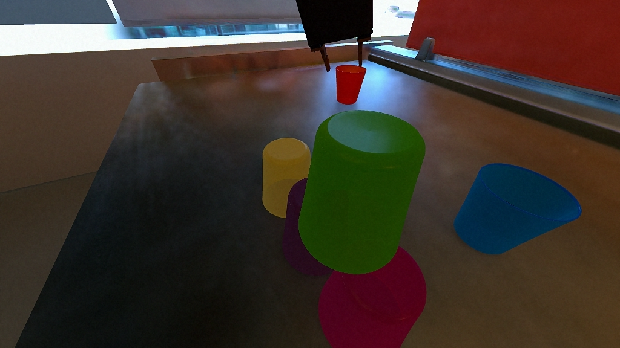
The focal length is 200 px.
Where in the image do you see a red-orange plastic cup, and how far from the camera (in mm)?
(355, 77), 497 mm

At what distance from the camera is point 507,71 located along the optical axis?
77.5cm

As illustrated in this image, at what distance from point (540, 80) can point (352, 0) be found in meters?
0.786

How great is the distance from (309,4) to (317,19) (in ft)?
0.093

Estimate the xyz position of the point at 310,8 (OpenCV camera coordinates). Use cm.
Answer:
(0.2, -32.4, 39.4)

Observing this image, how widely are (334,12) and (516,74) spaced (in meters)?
0.810

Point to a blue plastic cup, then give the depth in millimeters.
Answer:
(494, 215), 198 millimeters

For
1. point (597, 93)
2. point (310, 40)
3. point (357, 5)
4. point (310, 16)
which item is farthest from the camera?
point (597, 93)

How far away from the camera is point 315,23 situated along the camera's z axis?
0.414 m

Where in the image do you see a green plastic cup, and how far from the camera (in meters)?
(345,223), 0.109 meters

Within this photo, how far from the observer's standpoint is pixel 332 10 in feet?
1.277

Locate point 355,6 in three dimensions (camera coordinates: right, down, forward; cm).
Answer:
(8.4, -31.4, 37.7)

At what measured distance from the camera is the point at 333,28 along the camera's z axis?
41.4cm

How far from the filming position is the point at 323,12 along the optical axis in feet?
1.295

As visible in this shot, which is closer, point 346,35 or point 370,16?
point 370,16

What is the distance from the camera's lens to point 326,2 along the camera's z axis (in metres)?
0.380

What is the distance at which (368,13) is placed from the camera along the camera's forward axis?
38.2cm

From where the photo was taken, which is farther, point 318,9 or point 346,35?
point 346,35

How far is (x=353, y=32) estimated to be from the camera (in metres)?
0.413
